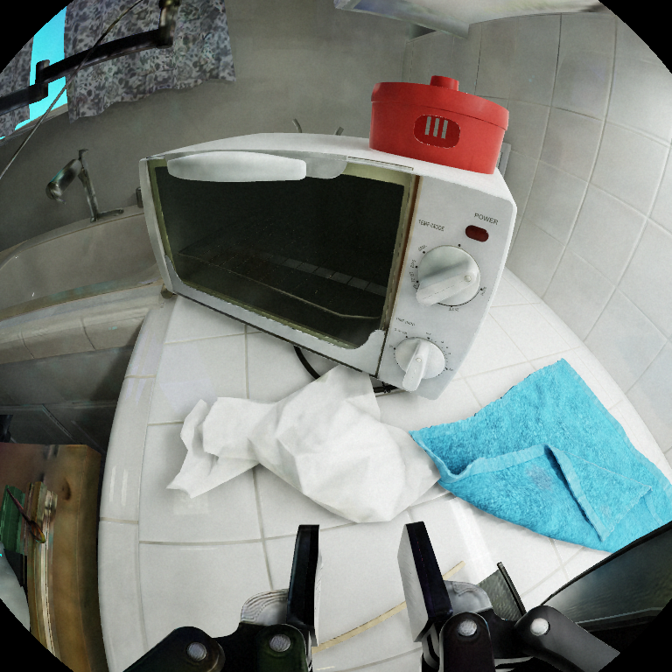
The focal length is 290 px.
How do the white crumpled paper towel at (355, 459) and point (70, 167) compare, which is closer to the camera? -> In this photo, of the white crumpled paper towel at (355, 459) and point (70, 167), the one closer to the camera is the white crumpled paper towel at (355, 459).
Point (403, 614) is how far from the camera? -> From the lens, point (403, 614) is about 5 inches away.
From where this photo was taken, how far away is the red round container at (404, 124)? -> From the viewpoint of this photo, the red round container at (404, 124) is 7 inches away.
